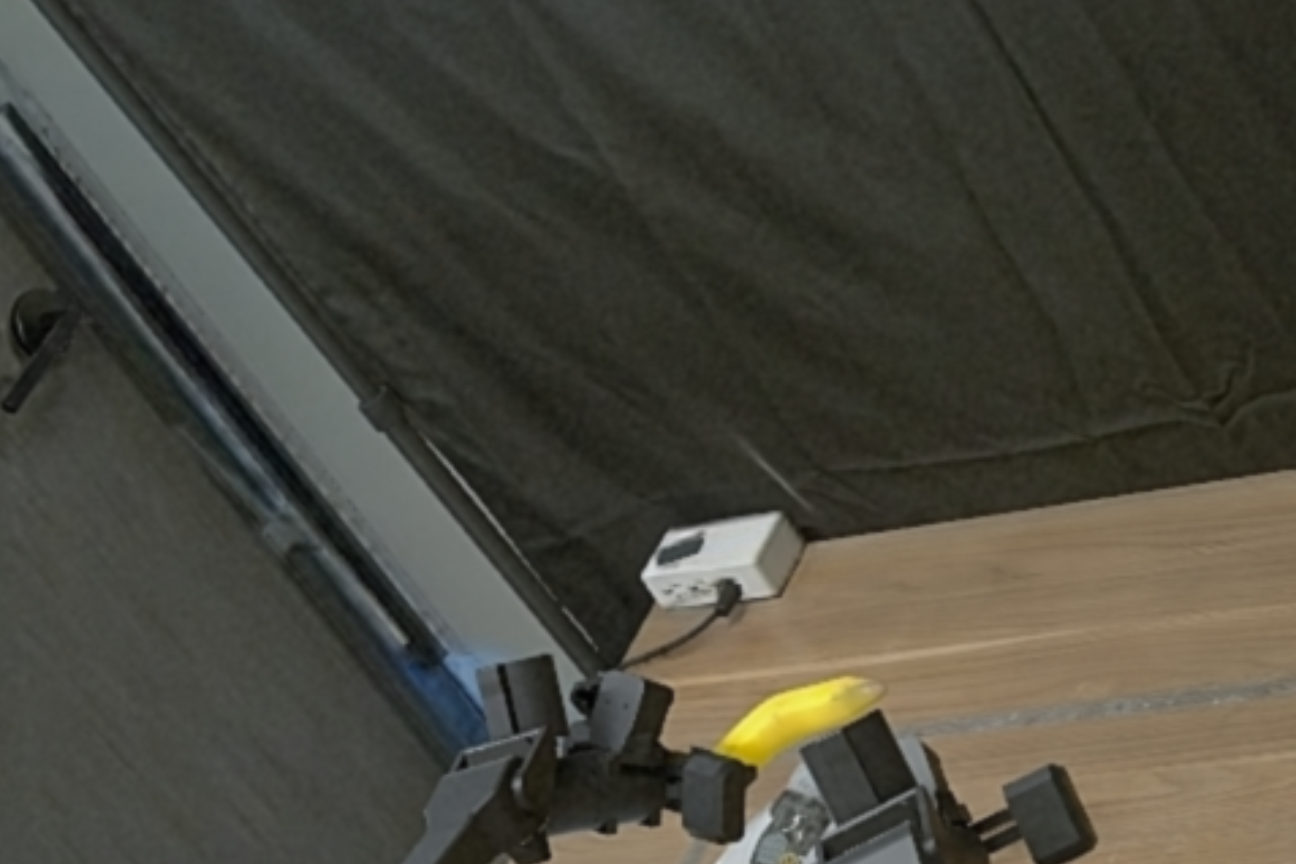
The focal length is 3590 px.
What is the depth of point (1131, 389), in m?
3.04
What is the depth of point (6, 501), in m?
4.21
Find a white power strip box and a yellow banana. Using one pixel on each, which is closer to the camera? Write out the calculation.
White power strip box: at (694, 574), depth ≈ 328.0 cm
Yellow banana: at (821, 707), depth ≈ 272.4 cm
Depths: 272.4 < 328.0
Closer: yellow banana
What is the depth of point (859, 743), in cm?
218.6
